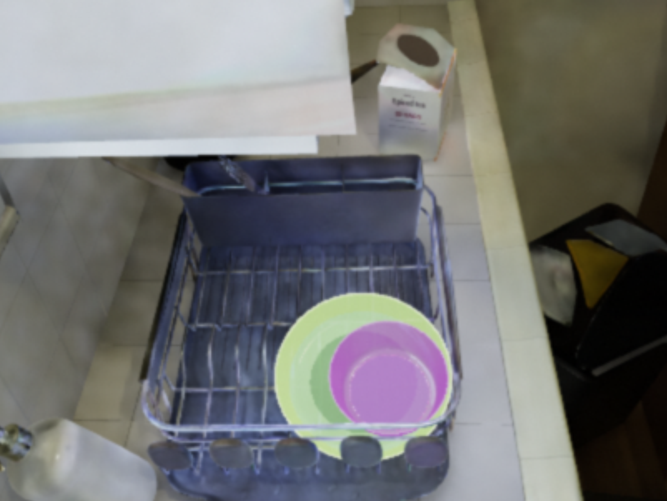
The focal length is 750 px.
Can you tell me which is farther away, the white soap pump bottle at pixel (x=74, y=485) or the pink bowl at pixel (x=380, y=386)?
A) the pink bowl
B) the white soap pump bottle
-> A
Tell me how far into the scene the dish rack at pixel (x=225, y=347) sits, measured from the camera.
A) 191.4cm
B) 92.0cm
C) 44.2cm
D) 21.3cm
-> B
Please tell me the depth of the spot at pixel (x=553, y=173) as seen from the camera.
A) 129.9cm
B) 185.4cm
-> B
